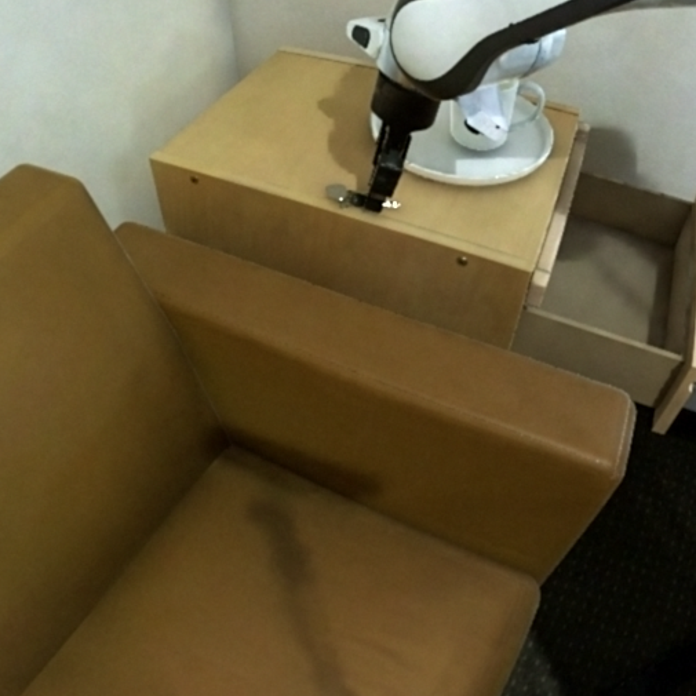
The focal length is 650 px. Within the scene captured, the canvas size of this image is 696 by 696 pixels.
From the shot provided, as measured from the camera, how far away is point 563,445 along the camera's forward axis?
0.62 m

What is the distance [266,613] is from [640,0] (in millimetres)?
724

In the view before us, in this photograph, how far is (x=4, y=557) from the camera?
609mm

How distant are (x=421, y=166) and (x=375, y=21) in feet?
0.78

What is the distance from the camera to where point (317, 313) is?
732 millimetres

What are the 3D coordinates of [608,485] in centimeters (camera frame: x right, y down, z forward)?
(26.4, 14.5, 62.2)

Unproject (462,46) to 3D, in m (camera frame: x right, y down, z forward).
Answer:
(0.092, -0.218, 0.446)

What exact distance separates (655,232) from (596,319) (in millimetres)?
224

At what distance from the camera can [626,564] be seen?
48.59 inches

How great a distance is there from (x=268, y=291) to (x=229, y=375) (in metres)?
0.12

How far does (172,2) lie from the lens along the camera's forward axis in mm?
1019

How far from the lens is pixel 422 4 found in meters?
0.45

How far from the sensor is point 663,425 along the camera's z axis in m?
0.80

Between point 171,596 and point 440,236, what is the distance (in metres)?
0.54

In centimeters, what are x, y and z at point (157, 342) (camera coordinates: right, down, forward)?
(-22.4, -0.4, 75.2)

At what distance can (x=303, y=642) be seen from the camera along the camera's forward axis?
0.73m

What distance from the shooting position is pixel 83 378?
667 mm
